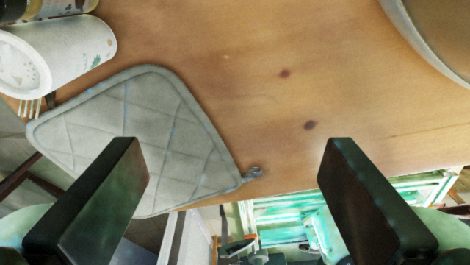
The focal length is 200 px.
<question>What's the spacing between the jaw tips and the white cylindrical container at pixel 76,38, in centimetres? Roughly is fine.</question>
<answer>15</answer>
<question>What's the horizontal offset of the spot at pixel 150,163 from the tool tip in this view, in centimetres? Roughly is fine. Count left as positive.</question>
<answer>11</answer>
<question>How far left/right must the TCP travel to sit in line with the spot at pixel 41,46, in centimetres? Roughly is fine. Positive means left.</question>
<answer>11</answer>
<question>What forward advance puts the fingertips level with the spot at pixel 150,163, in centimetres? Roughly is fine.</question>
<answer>14</answer>
